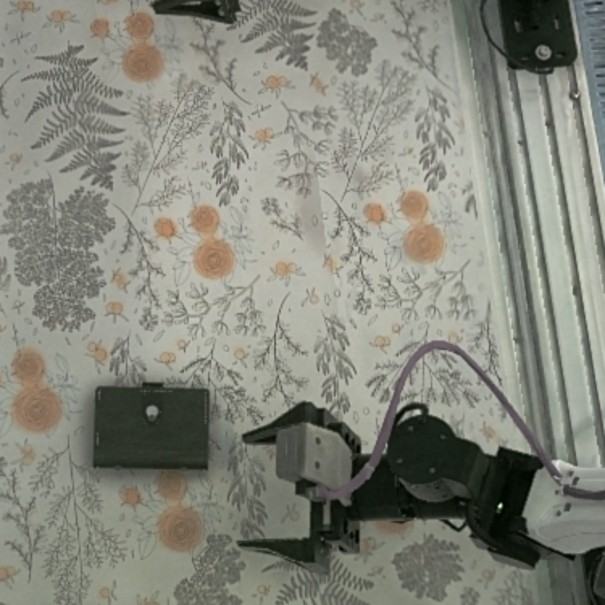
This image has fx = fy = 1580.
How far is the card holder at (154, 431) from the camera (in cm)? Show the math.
Physical size ≈ 10.6 cm
Edges: (93, 425), (209, 427)
Apparent size = √((209 - 93)² + (427 - 425)²) = 116 px
Depth = focal length × physical size / apparent size = 1580 × 10.6 / 116 = 144.4 cm
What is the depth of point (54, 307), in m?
1.49
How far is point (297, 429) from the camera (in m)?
1.27
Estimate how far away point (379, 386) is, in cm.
148.1
